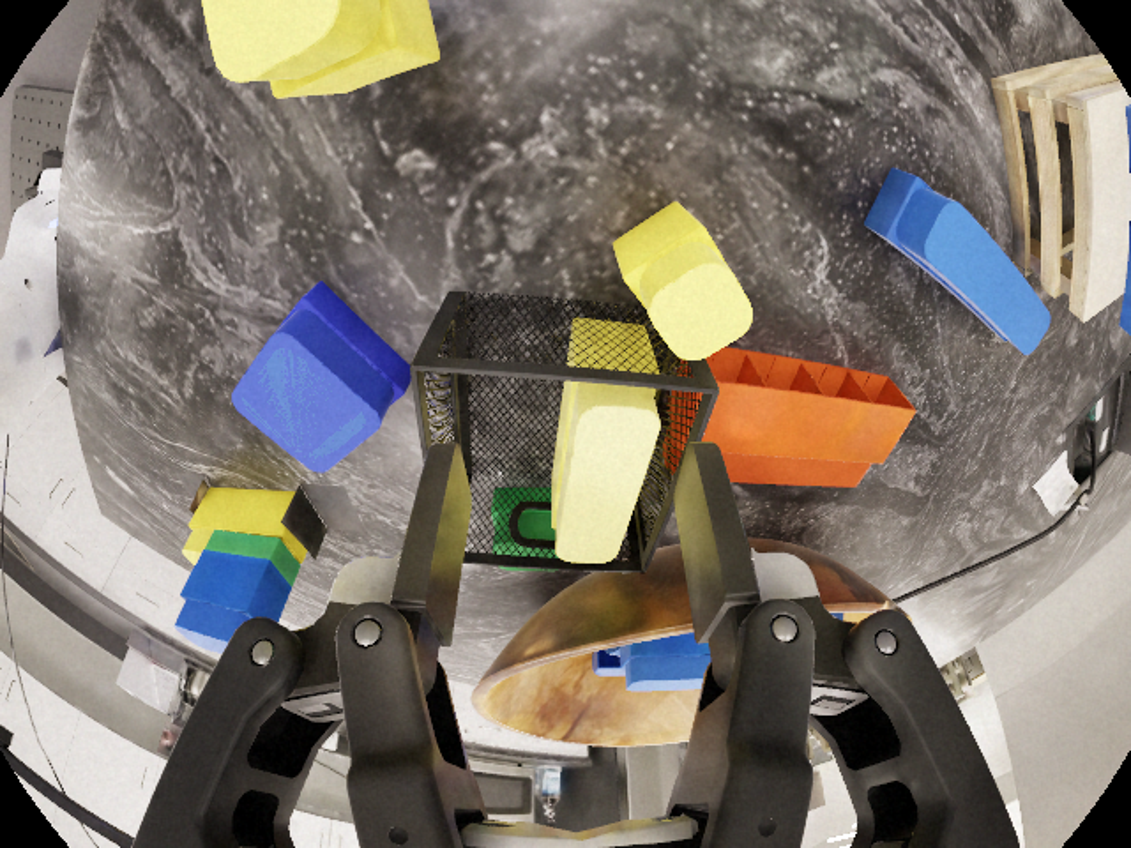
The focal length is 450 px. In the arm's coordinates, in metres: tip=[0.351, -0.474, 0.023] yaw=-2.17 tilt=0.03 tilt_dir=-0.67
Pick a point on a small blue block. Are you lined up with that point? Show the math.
Small blue block: at (318, 421)
Going straight down, the gripper lands at: (569, 287)
Error right in the picture ≈ -0.109 m
Error up in the picture ≈ -0.038 m
Picture right, in the arm's axes = (cos(yaw), sin(yaw)) = (cos(-2.17), sin(-2.17)) = (-0.564, -0.826)
Picture up, in the arm's axes = (-sin(yaw), cos(yaw)) = (0.826, -0.564)
Move = error right × picture right + error up × picture up = -0.109 × (-0.564, -0.826) + (-0.038) × (0.826, -0.564) = (0.030, 0.111) m
New position = tip + move = (0.351, -0.474) + (0.030, 0.111) = (0.381, -0.363) m
Distance to move = √(0.030² + 0.111²) = 0.115 m
Lined up (within 0.02 m)? 0.115 ≥ 0.02, so no
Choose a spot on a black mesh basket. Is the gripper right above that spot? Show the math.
Black mesh basket: at (430, 355)
Going straight down, the gripper lands at: (569, 287)
Error right in the picture ≈ -0.044 m
Error up in the picture ≈ 0.001 m
Picture right, in the arm's axes = (cos(yaw), sin(yaw)) = (cos(-2.17), sin(-2.17)) = (-0.564, -0.826)
Picture up, in the arm's axes = (-sin(yaw), cos(yaw)) = (0.826, -0.564)
Move = error right × picture right + error up × picture up = -0.044 × (-0.564, -0.826) + 0.001 × (0.826, -0.564) = (0.026, 0.036) m
New position = tip + move = (0.351, -0.474) + (0.026, 0.036) = (0.377, -0.438) m
Distance to move = √(0.026² + 0.036²) = 0.044 m
Lined up (within 0.02 m)? 0.044 ≥ 0.02, so no
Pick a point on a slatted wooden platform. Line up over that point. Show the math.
Slatted wooden platform: at (1054, 283)
Going straight down, the gripper lands at: (569, 287)
Error right in the picture ≈ 0.247 m
Error up in the picture ≈ 0.049 m
Picture right, in the arm's axes = (cos(yaw), sin(yaw)) = (cos(-2.17), sin(-2.17)) = (-0.564, -0.826)
Picture up, in the arm's axes = (-sin(yaw), cos(yaw)) = (0.826, -0.564)
Move = error right × picture right + error up × picture up = 0.247 × (-0.564, -0.826) + 0.049 × (0.826, -0.564) = (-0.099, -0.232) m
New position = tip + move = (0.351, -0.474) + (-0.099, -0.232) = (0.252, -0.706) m
Distance to move = √((-0.099)² + (-0.232)²) = 0.252 m
Already lined up (within 0.02 m)? 0.252 ≥ 0.02, so no
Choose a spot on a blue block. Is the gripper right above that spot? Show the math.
Blue block: at (257, 589)
Going straight down, the gripper lands at: (569, 287)
Error right in the picture ≈ -0.178 m
Error up in the picture ≈ -0.129 m
Picture right, in the arm's axes = (cos(yaw), sin(yaw)) = (cos(-2.17), sin(-2.17)) = (-0.564, -0.826)
Picture up, in the arm's axes = (-sin(yaw), cos(yaw)) = (0.826, -0.564)
Move = error right × picture right + error up × picture up = -0.178 × (-0.564, -0.826) + (-0.129) × (0.826, -0.564) = (-0.006, 0.220) m
New position = tip + move = (0.351, -0.474) + (-0.006, 0.220) = (0.345, -0.254) m
Distance to move = √((-0.006)² + 0.220²) = 0.220 m
Lined up (within 0.02 m)? 0.220 ≥ 0.02, so no
